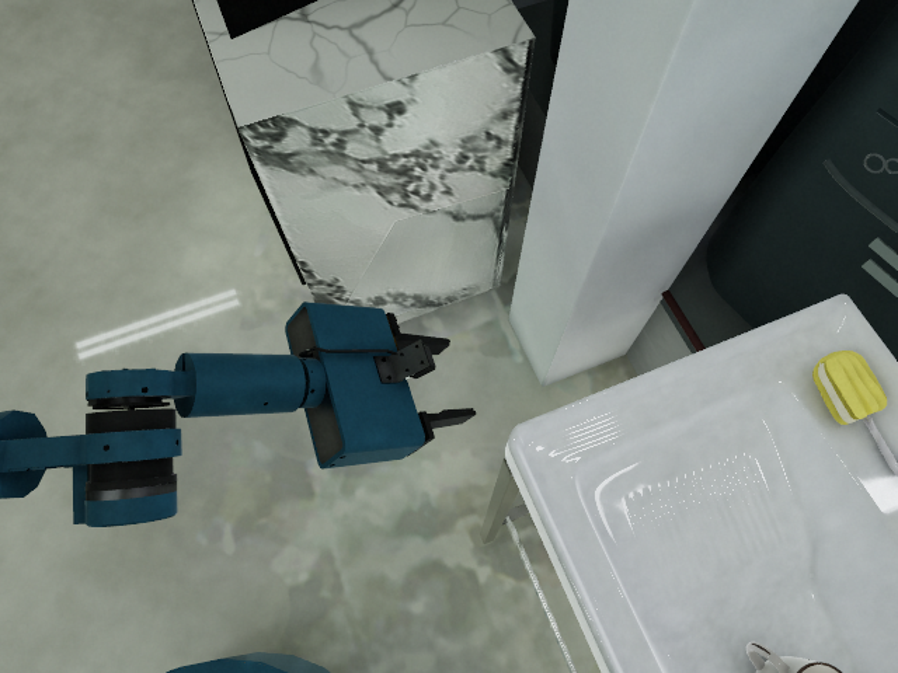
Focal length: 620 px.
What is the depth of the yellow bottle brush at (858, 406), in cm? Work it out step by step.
Real size ≈ 14.3 cm
Opposite edges: (832, 352), (889, 468)
Size in the image = √((889 - 832)² + (468 - 352)²) = 129 px
Distance = focal length · real size / size in the image = 620 · 14.3 / 129 = 68.7 cm
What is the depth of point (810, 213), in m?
0.947
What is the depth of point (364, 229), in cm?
122.5
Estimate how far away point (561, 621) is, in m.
1.350
